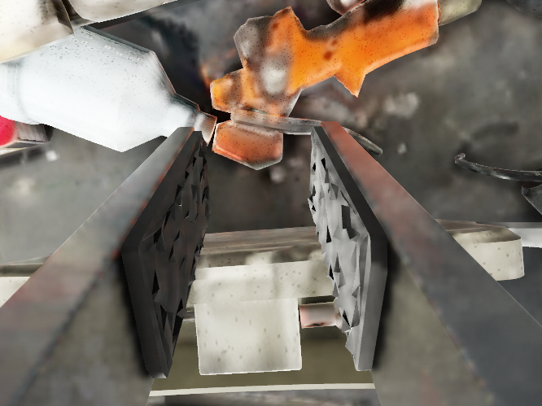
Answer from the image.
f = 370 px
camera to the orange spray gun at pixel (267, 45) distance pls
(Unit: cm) 19.0 cm
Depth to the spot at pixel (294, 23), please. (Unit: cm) 19.2 cm
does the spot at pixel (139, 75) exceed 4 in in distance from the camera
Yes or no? yes
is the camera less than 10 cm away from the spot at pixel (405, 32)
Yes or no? no
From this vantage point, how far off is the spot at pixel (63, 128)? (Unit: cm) 18.0 cm
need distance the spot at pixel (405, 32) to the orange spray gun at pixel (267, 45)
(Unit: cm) 7.5 cm
